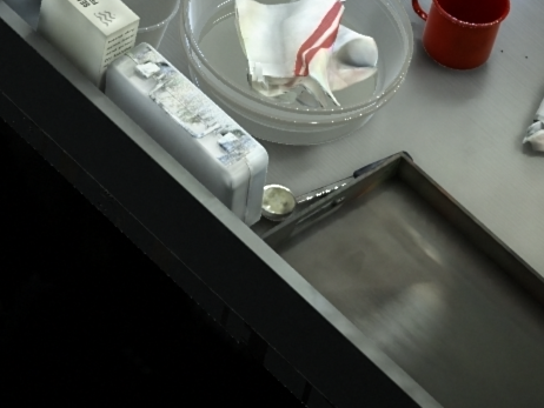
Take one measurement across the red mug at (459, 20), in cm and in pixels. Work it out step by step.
Real span: about 10.2 cm
Edge pixels: (424, 30), (509, 7)
Span in pixels = sqrt((509 - 424)^2 + (30 - 7)^2) = 88 px
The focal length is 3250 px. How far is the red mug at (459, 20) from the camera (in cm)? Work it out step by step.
Distance = focal length * real span / span in pixels = 3250 * 10.2 / 88 = 376.7 cm
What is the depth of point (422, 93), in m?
3.659
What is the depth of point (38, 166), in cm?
385.9
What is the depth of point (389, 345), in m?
3.388
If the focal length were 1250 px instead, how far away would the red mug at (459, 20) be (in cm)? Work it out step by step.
Distance = focal length * real span / span in pixels = 1250 * 10.2 / 88 = 144.9 cm
